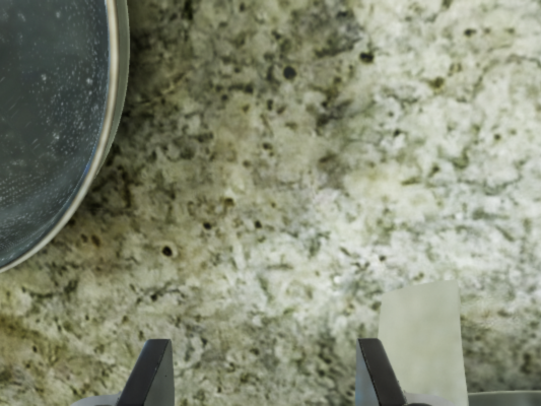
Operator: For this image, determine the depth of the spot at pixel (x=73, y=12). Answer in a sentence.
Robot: In this image, the depth of the spot at pixel (x=73, y=12) is roughly 29 centimetres.
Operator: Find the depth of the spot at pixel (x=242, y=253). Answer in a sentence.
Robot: Seen from the camera, the spot at pixel (x=242, y=253) lies at a depth of 31 centimetres.
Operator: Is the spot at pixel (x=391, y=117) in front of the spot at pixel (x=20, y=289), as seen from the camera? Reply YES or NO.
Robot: YES.
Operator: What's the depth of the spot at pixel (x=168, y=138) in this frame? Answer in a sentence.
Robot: The spot at pixel (x=168, y=138) has a depth from the camera of 30 centimetres.
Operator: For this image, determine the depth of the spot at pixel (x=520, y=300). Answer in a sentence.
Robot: The estimated depth of the spot at pixel (x=520, y=300) from the camera is 28 centimetres.
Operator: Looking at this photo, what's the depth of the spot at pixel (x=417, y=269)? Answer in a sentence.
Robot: The distance from the camera to the spot at pixel (x=417, y=269) is 29 centimetres.
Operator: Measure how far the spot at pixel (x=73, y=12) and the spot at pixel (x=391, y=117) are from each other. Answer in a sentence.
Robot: The distance from the spot at pixel (x=73, y=12) to the spot at pixel (x=391, y=117) is 17 centimetres.
